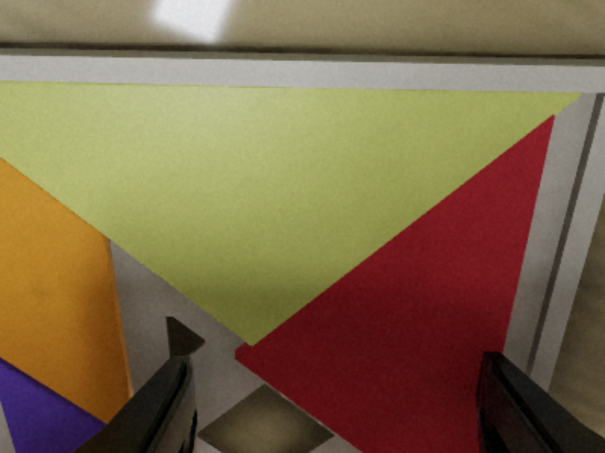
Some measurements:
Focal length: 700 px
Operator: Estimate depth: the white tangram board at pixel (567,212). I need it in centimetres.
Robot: 13.4 cm
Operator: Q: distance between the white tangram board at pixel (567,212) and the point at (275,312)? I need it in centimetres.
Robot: 6.1 cm
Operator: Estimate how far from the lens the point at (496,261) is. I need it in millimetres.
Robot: 137 mm
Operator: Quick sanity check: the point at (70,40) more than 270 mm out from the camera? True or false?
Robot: False
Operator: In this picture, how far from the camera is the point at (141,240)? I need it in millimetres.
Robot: 134 mm
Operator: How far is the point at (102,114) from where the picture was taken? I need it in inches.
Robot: 4.8 in
